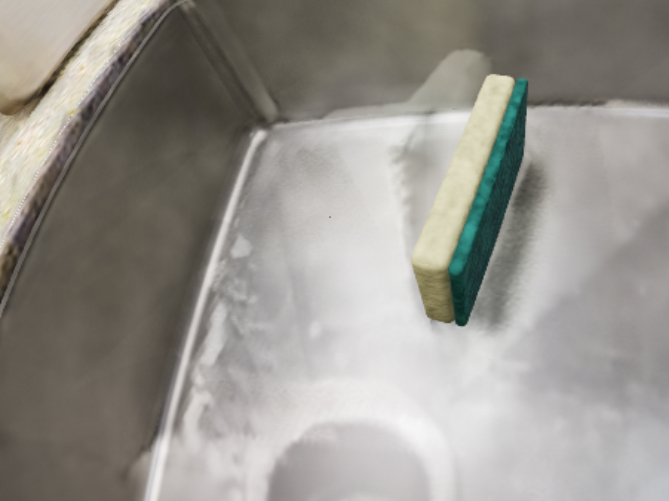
Operator: How far into the scene is the point at (83,347), counting from the camera? (Unit: centimeters) Digits only.
Robot: 21.1
Operator: Depth of the point at (281,454) from the viewer? (Unit: centimeters) Digits only.
Robot: 23.0
Operator: closest to cam between the point at (163,347) and the point at (396,390)?
Robot: point at (396,390)
Operator: Range to the point at (444,166)? (Unit: centimeters) Digits only.
Robot: 29.3
